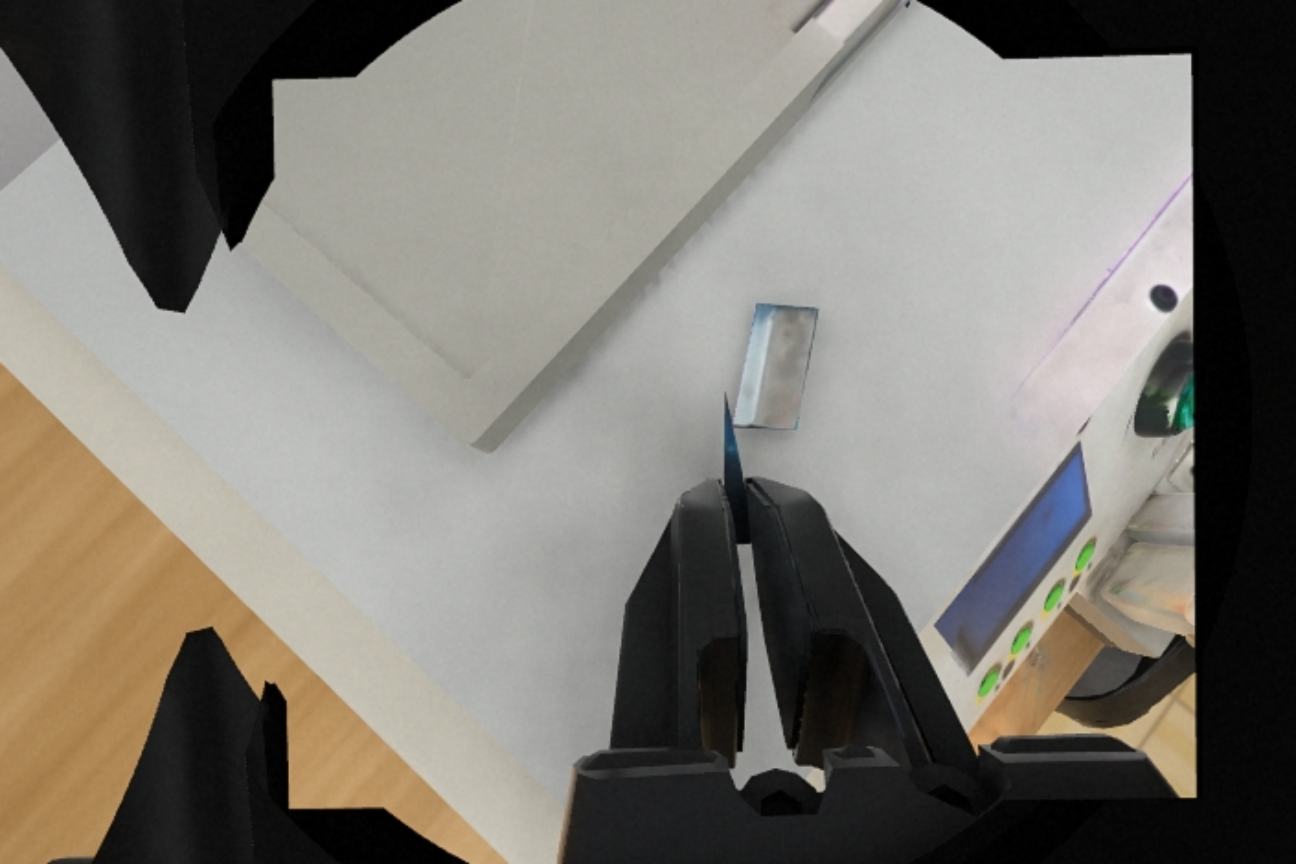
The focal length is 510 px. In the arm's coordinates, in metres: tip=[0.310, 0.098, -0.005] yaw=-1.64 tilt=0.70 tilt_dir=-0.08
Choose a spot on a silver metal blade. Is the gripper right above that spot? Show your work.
Silver metal blade: at (773, 377)
Going straight down, the gripper lands at: (721, 501)
Error right in the picture ≈ 0.016 m
Error up in the picture ≈ 0.034 m
Picture right, in the arm's axes = (cos(yaw), sin(yaw)) = (cos(-1.64), sin(-1.64)) = (-0.069, -0.998)
Picture up, in the arm's axes = (-sin(yaw), cos(yaw)) = (0.998, -0.069)
Move = error right × picture right + error up × picture up = 0.016 × (-0.069, -0.998) + 0.034 × (0.998, -0.069) = (0.033, -0.018) m
Goal = tip + move = (0.310, 0.098) + (0.033, -0.018) = (0.343, 0.080) m
Distance to move = √(0.033² + (-0.018)²) = 0.038 m
Lined up (within 0.02 m)? 0.038 ≥ 0.02, so no
